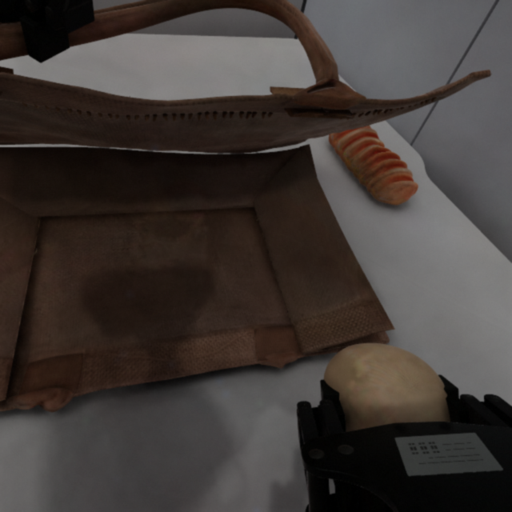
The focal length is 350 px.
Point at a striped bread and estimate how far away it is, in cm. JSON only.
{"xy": [377, 170], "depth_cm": 42.3}
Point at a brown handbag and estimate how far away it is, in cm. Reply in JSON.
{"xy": [206, 249], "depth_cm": 33.6}
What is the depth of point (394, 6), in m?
0.52
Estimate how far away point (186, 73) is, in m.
0.56
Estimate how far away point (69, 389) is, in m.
0.23
